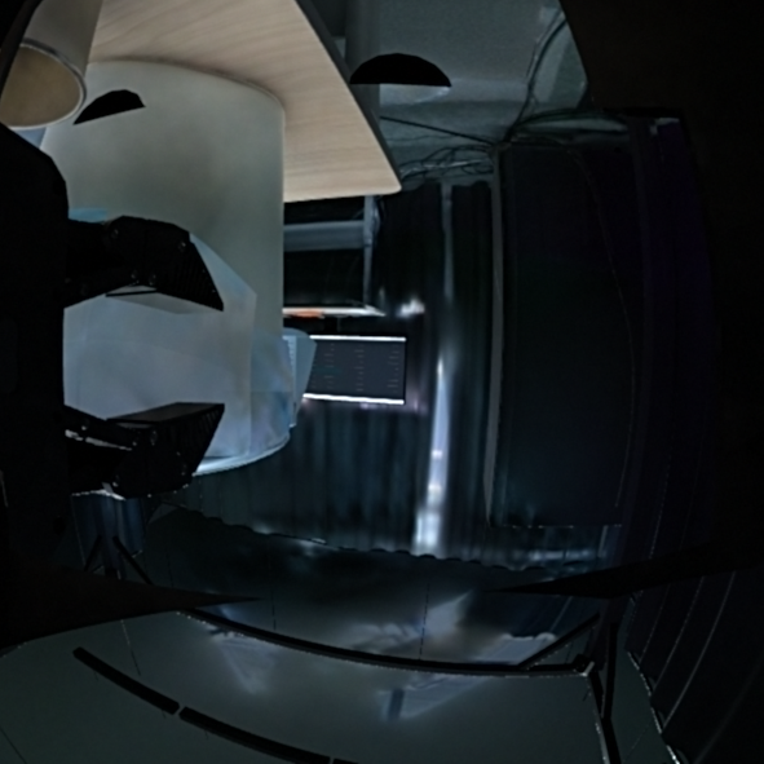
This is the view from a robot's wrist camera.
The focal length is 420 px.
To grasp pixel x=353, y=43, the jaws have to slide right.
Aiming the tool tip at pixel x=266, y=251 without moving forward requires 2 centimeters to the right and 7 centimeters up.
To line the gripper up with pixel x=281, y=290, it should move 2 centimeters to the right and 5 centimeters up.
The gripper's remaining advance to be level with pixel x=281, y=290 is 7 centimeters.
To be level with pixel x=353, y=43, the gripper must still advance 13 centimeters.
